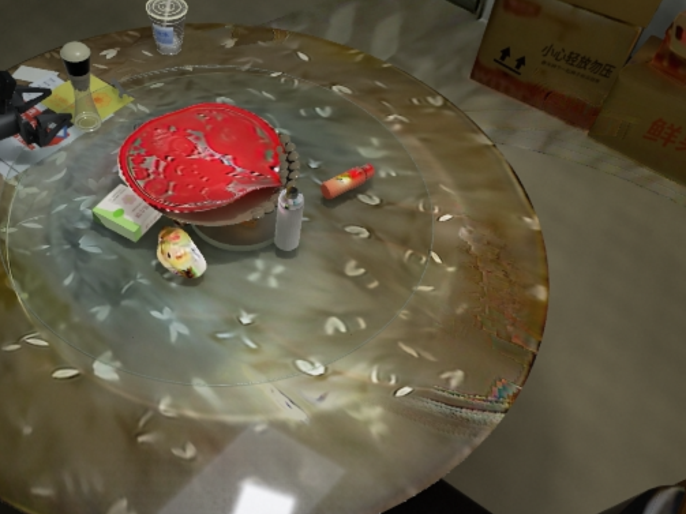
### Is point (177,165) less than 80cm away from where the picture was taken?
Nope.

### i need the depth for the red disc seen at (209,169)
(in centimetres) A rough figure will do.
140cm.

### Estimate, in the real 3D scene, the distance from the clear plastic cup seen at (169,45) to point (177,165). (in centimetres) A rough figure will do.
52cm.

